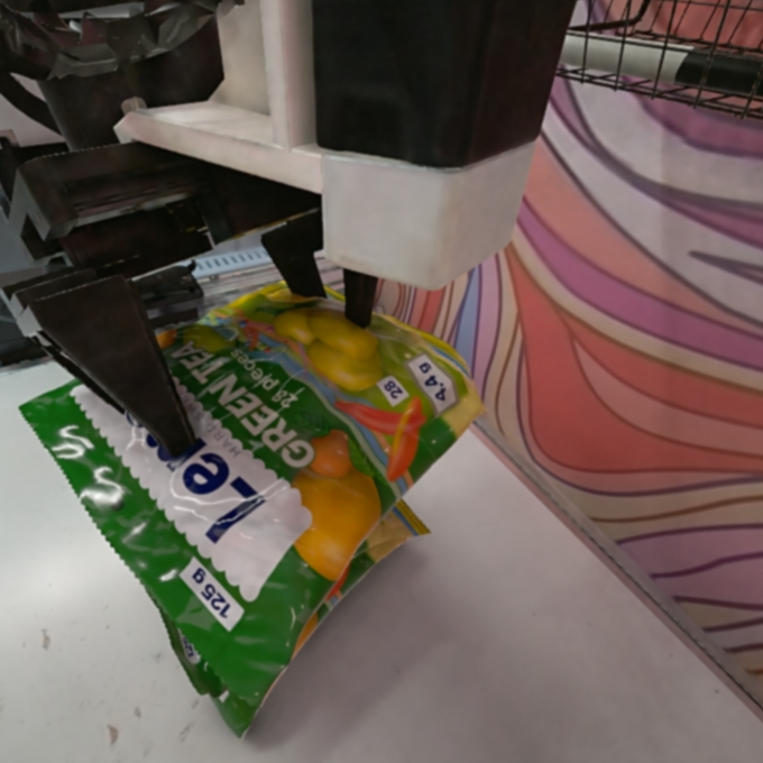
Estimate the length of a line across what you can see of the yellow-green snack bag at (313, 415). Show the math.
Physical span: about 13.0 cm
Edges: (128, 566), (420, 330)
Apparent span = sqrt((420 - 128)^2 + (566 - 330)^2) = 375 px
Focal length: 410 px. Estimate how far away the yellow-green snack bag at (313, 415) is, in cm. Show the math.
Depth = focal length * physical span / apparent span = 410 * 13.0 / 375 = 14.2 cm
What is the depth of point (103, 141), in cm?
11.0
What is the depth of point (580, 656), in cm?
24.2
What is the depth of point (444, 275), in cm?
7.1
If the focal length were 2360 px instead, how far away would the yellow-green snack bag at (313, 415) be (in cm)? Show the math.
Depth = focal length * physical span / apparent span = 2360 * 13.0 / 375 = 81.8 cm
